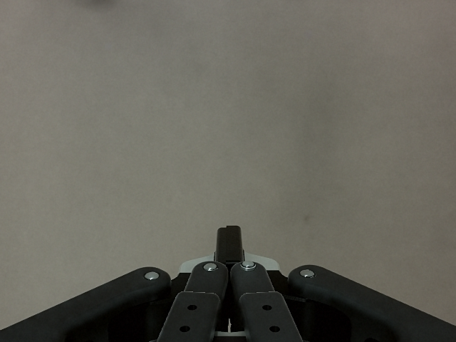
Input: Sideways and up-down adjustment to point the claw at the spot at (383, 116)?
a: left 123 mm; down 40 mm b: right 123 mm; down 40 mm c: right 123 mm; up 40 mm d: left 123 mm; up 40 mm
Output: c
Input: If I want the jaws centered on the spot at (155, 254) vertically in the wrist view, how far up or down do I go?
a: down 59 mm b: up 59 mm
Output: a
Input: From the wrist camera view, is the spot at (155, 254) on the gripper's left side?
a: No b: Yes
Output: b
